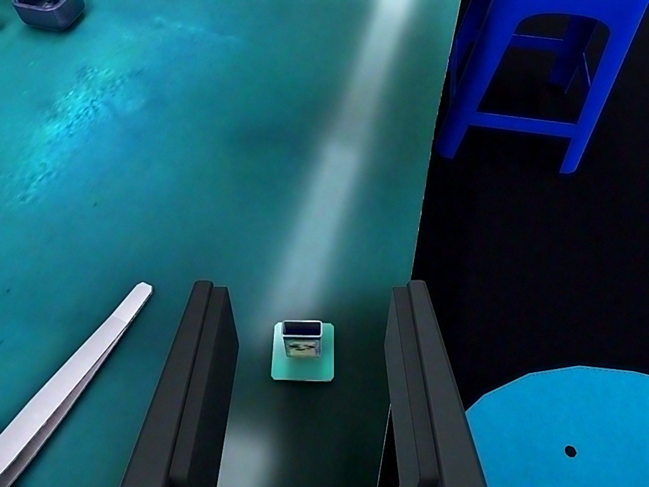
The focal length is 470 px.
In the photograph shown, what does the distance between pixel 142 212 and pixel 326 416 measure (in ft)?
0.393

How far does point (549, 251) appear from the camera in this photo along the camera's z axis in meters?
1.068

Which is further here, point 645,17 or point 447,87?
point 645,17

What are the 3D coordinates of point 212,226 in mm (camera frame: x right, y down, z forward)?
(-49, -7, 208)

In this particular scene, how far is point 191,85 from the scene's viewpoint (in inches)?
10.17

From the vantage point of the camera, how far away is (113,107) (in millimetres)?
249

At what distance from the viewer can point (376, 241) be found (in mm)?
204

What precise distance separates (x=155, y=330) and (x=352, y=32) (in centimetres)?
20.8

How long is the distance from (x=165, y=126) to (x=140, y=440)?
7.66 inches

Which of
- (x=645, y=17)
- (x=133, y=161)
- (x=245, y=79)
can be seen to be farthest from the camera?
(x=645, y=17)

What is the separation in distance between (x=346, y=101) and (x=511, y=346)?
82.9cm

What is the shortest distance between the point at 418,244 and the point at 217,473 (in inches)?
39.76

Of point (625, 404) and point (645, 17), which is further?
point (645, 17)

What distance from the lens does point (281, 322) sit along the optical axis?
18.3 centimetres

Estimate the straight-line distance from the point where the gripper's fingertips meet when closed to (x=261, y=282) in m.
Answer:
0.085

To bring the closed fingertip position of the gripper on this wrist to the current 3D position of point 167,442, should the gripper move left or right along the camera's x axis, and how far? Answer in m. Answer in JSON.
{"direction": "left", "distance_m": 0.022}

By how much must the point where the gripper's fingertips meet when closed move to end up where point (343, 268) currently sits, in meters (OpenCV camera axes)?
(0.011, -0.007, 0.086)

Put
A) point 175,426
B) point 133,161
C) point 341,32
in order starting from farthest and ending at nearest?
1. point 341,32
2. point 133,161
3. point 175,426

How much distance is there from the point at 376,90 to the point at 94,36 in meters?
0.171

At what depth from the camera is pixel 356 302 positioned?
188 mm

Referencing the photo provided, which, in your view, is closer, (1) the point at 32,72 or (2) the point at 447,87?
(1) the point at 32,72

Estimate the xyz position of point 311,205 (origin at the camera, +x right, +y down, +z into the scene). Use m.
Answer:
(-0.006, -0.017, 0.215)

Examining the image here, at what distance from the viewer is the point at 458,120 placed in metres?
1.132

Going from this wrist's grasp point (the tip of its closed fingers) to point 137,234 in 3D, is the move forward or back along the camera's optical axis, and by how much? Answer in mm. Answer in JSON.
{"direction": "forward", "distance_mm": 94}

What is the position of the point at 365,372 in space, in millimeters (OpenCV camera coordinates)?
(15, 47, 173)

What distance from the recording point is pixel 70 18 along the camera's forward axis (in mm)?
282

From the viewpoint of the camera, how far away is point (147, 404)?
0.545 ft
